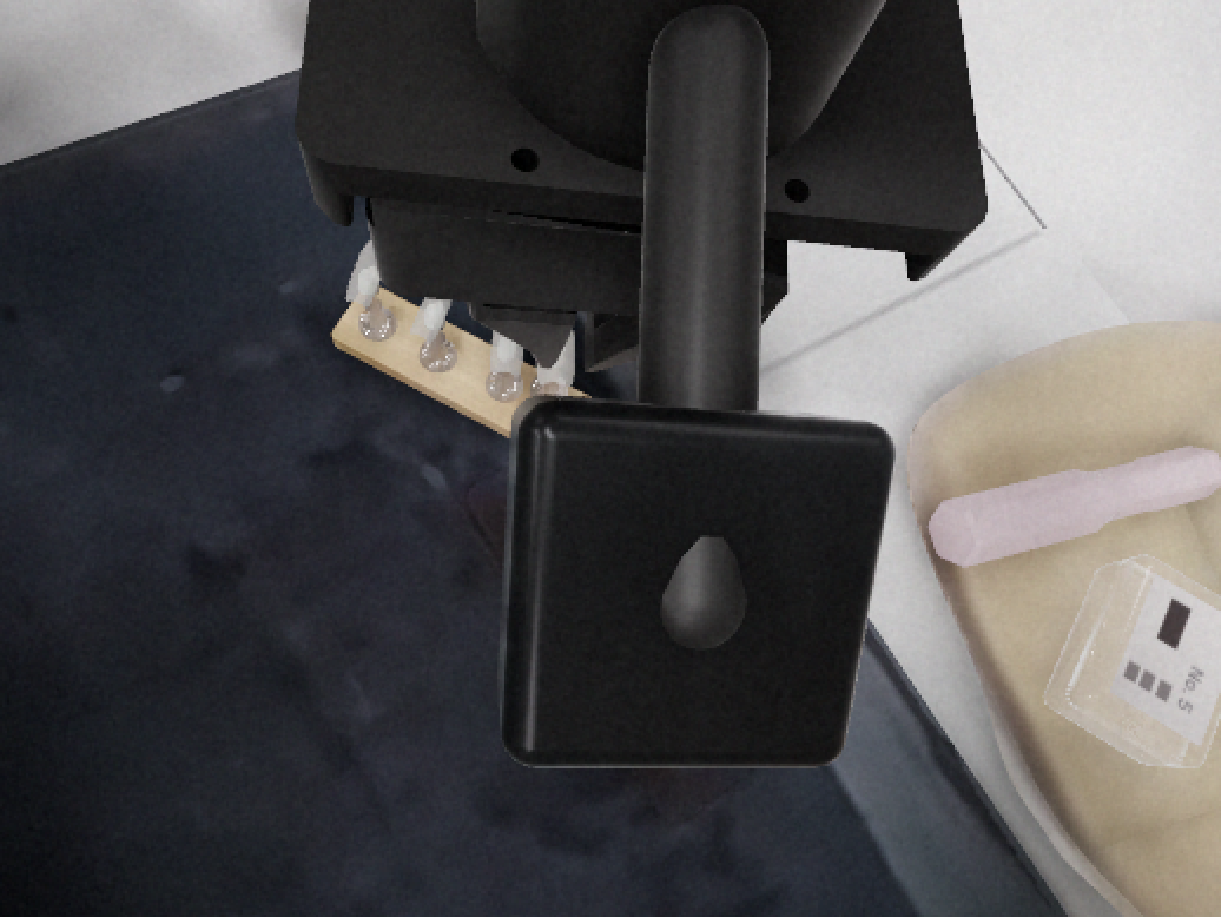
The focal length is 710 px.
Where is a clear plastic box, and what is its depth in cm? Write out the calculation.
Pixel: (1118, 654)
Edge pixels: (1115, 746), (1187, 578)
Size in pixels = sqrt((1187 - 1115)**2 + (746 - 578)**2) = 183 px
Actual size ~ 5.8 cm
Depth = focal length * actual size / size in pixels = 710 * 5.8 / 183 = 22.5 cm
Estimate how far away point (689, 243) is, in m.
0.076
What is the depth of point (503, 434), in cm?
23.1
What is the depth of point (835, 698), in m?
0.082
